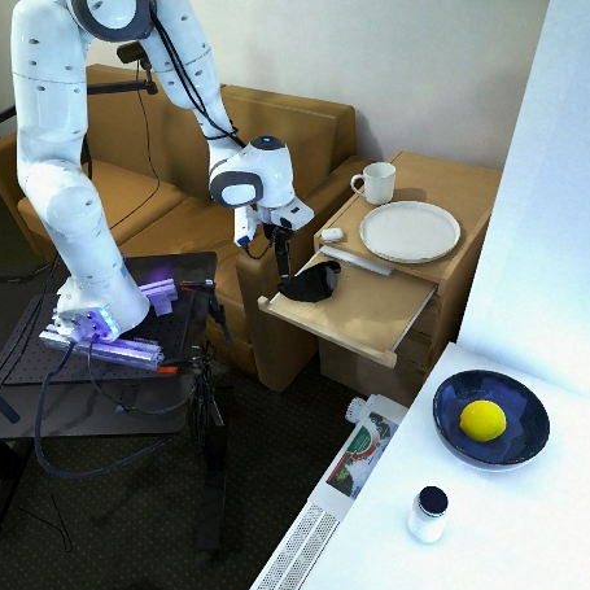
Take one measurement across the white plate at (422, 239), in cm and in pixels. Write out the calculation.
True size ≈ 26.5 cm
Edges: (360, 232), (460, 232)
Apparent size = 460 − 360 = 100 px
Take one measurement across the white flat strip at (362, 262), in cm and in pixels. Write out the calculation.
True size ≈ 21.1 cm
Edges: (320, 248), (390, 272)
Apparent size = √((390 − 320)² + (272 − 248)²) = 74 px
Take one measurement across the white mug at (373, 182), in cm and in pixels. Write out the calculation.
True size ≈ 12.4 cm
Edges: (373, 163), (373, 204)
Apparent size = 204 − 163 = 41 px
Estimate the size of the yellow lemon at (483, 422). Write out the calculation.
True size ≈ 6.8 cm
Edges: (483, 401), (483, 442)
Apparent size = 442 − 401 = 41 px
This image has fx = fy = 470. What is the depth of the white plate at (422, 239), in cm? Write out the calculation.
Depth = focal length × true size ÷ apparent size = 470 × 26.5 ÷ 100 = 124.5 cm
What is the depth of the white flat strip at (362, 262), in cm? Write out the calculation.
Depth = focal length × true size ÷ apparent size = 470 × 21.1 ÷ 74 = 134.0 cm
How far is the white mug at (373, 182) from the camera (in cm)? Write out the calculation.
Depth = focal length × true size ÷ apparent size = 470 × 12.4 ÷ 41 = 142.1 cm
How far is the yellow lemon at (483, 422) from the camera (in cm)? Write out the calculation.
Depth = focal length × true size ÷ apparent size = 470 × 6.8 ÷ 41 = 78.0 cm
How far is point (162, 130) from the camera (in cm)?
211.2
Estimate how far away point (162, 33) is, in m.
0.736
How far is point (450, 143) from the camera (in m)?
1.544
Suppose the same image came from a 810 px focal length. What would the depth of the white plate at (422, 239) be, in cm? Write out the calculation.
Depth = focal length × true size ÷ apparent size = 810 × 26.5 ÷ 100 = 214.7 cm
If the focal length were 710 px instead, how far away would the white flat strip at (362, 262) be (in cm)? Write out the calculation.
Depth = focal length × true size ÷ apparent size = 710 × 21.1 ÷ 74 = 202.4 cm
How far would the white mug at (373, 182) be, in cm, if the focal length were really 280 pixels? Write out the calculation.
Depth = focal length × true size ÷ apparent size = 280 × 12.4 ÷ 41 = 84.7 cm
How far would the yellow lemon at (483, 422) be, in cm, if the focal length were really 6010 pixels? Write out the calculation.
Depth = focal length × true size ÷ apparent size = 6010 × 6.8 ÷ 41 = 996.8 cm
